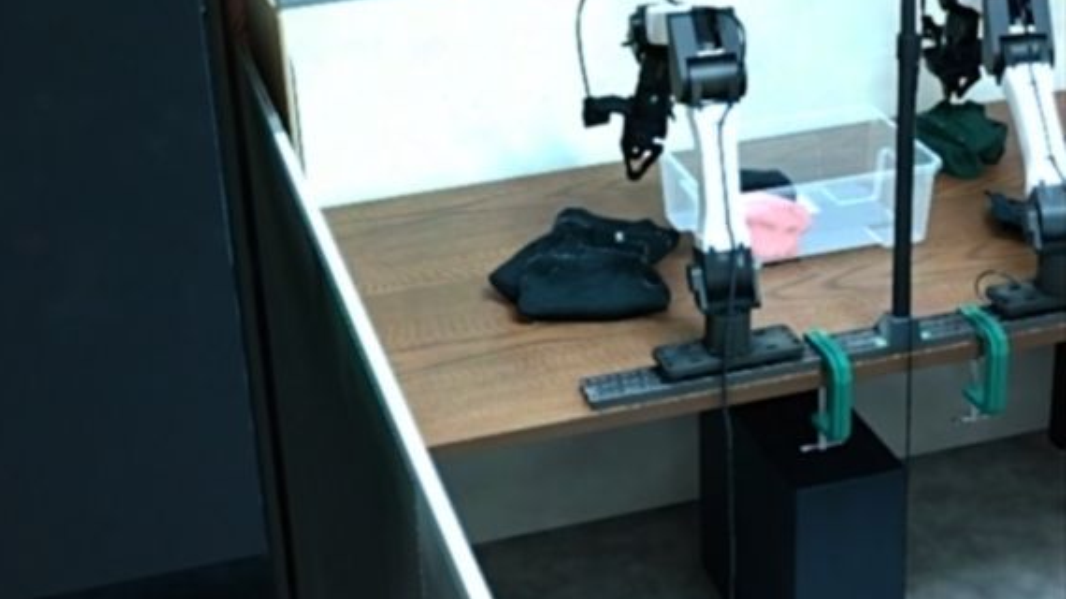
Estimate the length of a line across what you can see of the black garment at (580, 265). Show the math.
True size ≈ 22.7 cm
Edge pixels: (503, 262), (654, 269)
Size in the image = sqrt((654 - 503)^2 + (269 - 262)^2) = 151 px
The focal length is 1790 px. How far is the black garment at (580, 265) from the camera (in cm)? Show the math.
Depth = focal length * true size / size in the image = 1790 * 22.7 / 151 = 269.1 cm
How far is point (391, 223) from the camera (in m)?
2.98
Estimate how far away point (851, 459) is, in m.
2.82
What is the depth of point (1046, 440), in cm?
359.4
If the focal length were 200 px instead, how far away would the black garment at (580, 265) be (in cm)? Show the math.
Depth = focal length * true size / size in the image = 200 * 22.7 / 151 = 30.1 cm
